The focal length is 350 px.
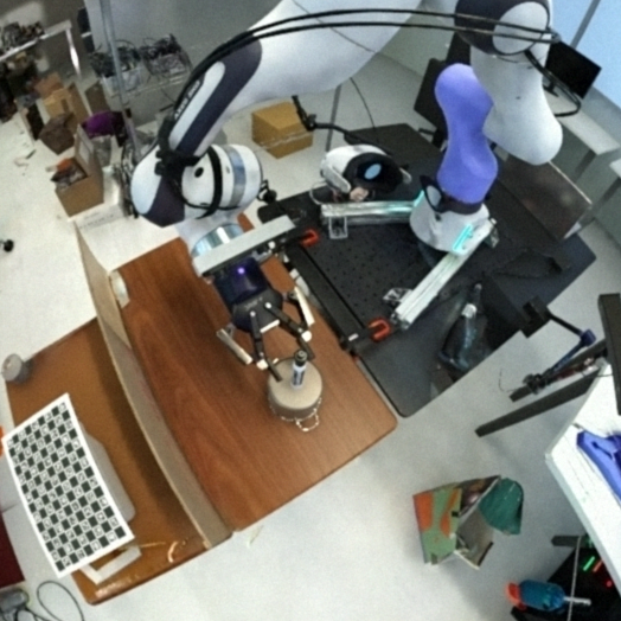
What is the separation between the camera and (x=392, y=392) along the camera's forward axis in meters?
0.634

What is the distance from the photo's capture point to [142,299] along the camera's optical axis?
666 mm

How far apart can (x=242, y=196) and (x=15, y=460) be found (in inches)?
25.72

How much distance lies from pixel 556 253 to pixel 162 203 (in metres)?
1.051

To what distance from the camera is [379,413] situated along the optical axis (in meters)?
0.593

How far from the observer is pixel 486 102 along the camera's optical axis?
46.8 centimetres

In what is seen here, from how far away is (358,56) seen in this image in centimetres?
27.0

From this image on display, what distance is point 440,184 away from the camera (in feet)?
2.152

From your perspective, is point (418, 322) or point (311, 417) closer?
point (311, 417)

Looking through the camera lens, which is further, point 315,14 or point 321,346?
point 321,346

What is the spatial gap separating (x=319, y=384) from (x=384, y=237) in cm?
43.3

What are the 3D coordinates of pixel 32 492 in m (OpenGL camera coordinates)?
(-0.532, -0.324, -0.446)

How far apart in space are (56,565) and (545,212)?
1.545 meters

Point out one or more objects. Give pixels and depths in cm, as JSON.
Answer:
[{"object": "blue cylinder", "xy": [545, 594], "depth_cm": 82.0}, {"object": "calibration board", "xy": [84, 510], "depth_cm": 45.3}, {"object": "laptop", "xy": [557, 211], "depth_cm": 87.4}]

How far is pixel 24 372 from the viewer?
64.8 centimetres

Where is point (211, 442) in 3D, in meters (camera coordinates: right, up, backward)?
(-0.169, -0.219, -0.542)

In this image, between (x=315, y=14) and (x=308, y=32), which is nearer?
(x=315, y=14)

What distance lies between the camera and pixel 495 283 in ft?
2.633
